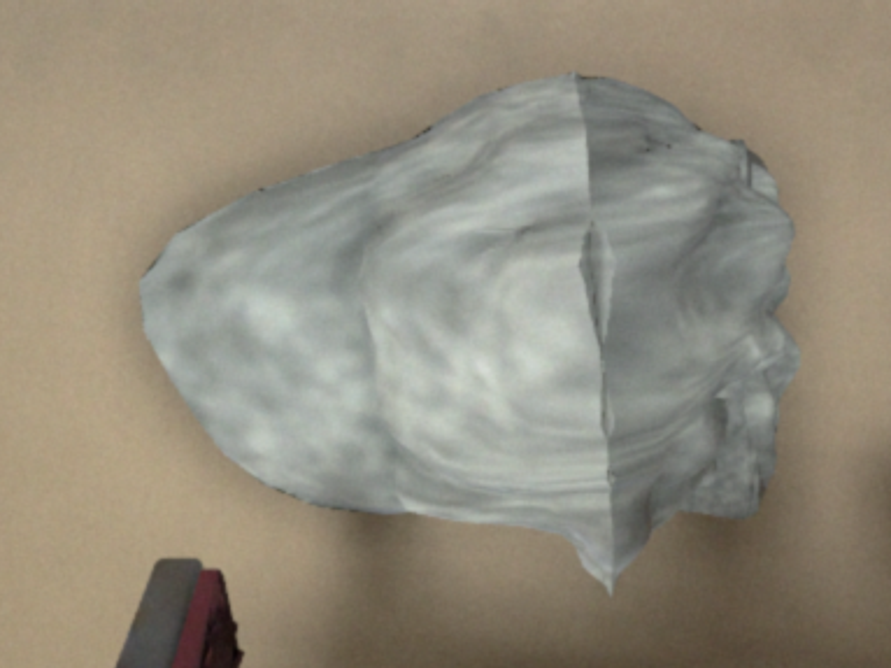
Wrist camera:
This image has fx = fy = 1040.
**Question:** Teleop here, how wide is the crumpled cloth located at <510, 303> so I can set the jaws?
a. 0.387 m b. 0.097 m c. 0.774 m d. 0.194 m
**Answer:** b.

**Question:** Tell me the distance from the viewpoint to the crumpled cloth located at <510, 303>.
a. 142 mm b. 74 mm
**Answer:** a.

